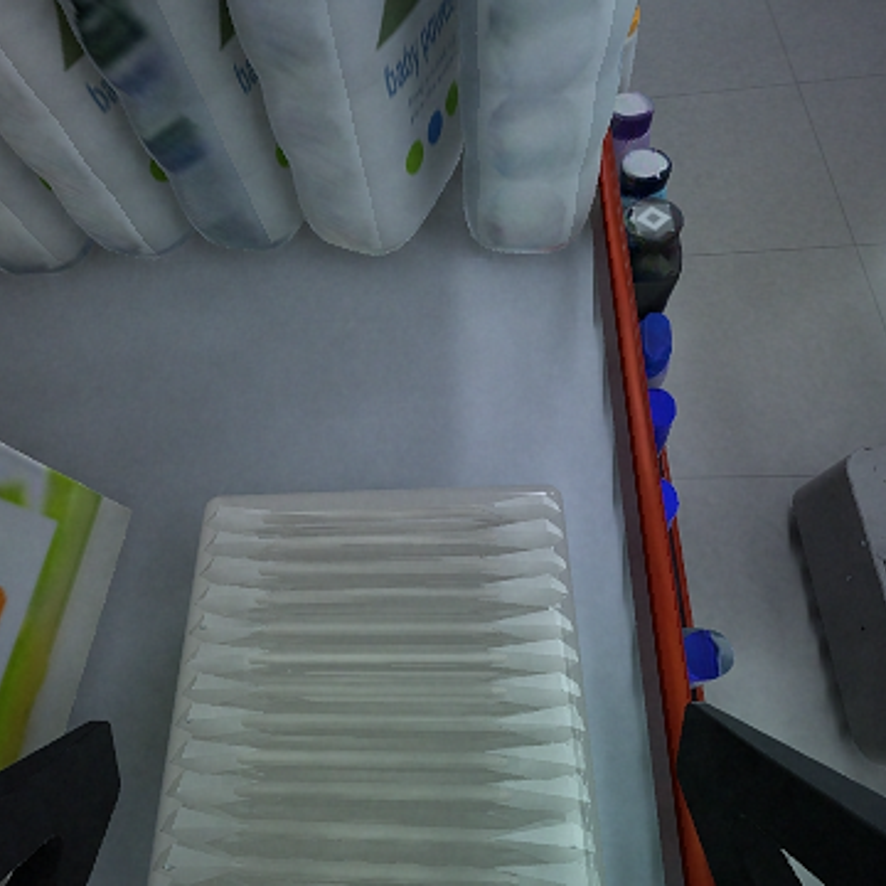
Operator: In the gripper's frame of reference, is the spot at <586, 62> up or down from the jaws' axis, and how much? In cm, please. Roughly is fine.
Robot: Up: 11 cm
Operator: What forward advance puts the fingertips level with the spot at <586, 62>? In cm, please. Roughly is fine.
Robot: Roughly 6 cm
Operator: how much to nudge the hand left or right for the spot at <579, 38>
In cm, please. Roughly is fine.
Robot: Right: 4 cm
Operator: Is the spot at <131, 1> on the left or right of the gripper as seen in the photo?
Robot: Left
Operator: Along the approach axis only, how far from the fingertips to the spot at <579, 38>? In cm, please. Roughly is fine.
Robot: Roughly 6 cm
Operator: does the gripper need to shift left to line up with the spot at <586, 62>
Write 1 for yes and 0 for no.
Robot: 0
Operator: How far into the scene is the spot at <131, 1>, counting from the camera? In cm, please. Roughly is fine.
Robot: Roughly 12 cm
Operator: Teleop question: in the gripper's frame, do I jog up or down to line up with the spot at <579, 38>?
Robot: Up
